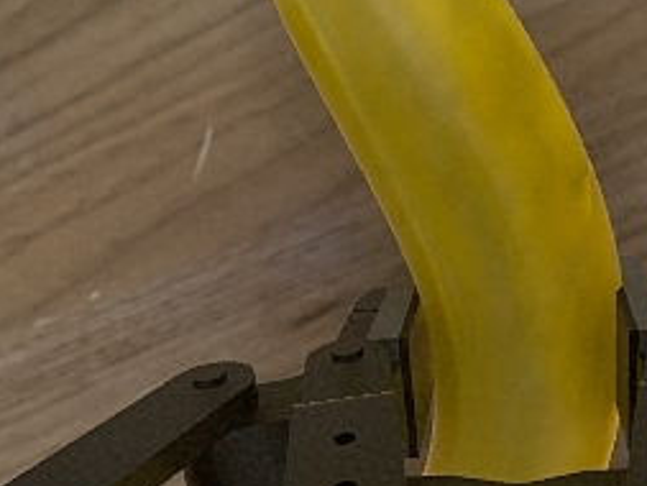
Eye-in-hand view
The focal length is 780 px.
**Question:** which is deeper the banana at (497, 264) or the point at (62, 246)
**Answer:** point at (62, 246)

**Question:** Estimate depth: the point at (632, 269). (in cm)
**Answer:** 13.7

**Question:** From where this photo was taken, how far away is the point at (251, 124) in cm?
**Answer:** 19.2

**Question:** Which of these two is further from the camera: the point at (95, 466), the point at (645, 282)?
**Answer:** point at (645, 282)

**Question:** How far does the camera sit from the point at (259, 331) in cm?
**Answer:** 20.8

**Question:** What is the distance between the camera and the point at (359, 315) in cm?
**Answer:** 14.4

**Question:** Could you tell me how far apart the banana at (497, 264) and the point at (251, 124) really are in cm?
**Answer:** 8.8

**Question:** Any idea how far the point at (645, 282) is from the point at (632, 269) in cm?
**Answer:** 0.7

